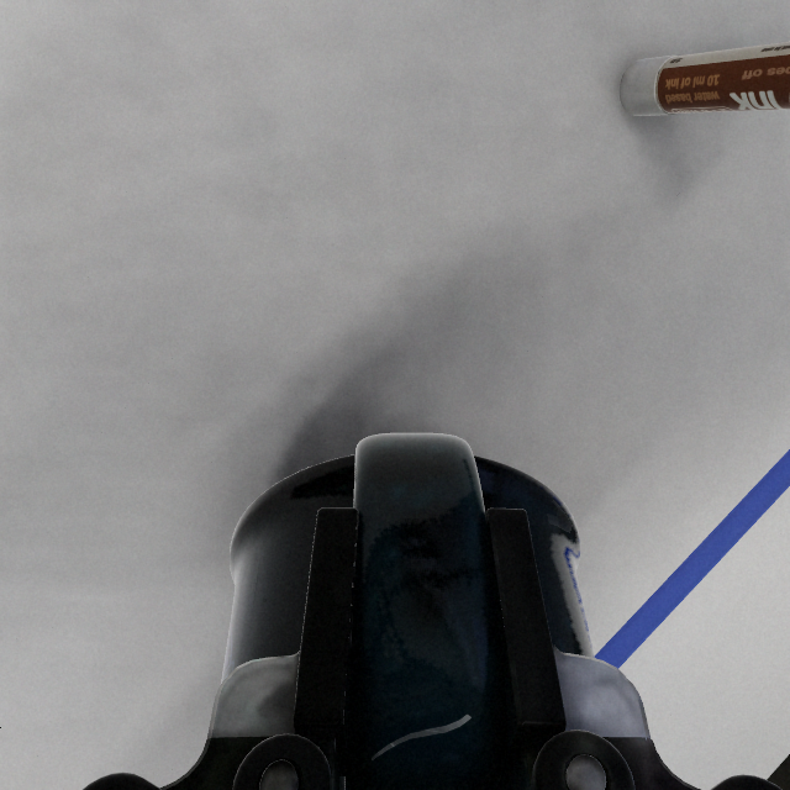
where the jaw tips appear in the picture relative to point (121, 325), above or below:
Below.
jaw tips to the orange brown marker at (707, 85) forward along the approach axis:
5.3 inches.
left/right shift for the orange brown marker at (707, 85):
3.5 inches right.
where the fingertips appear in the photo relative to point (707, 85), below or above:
Below.
